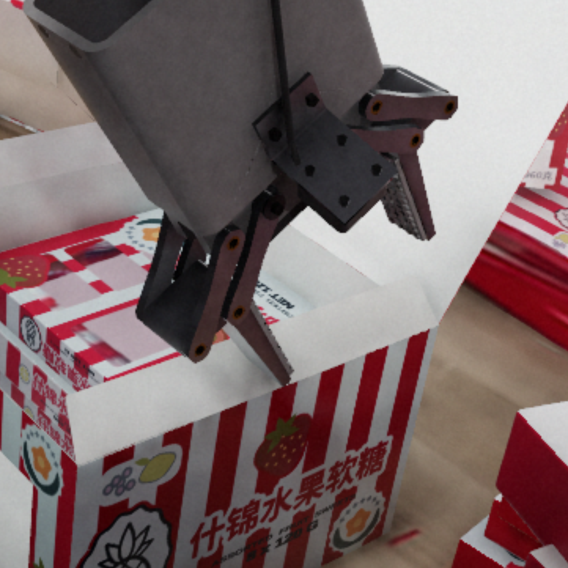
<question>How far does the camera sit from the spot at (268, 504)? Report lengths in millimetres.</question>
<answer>598 millimetres</answer>
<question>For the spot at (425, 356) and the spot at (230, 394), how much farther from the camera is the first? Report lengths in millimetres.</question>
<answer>85 millimetres</answer>
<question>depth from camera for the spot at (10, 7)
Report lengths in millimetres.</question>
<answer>842 millimetres</answer>
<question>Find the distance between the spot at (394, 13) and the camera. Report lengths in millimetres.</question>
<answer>676 millimetres</answer>
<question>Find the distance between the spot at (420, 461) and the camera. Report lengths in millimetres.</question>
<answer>748 millimetres</answer>
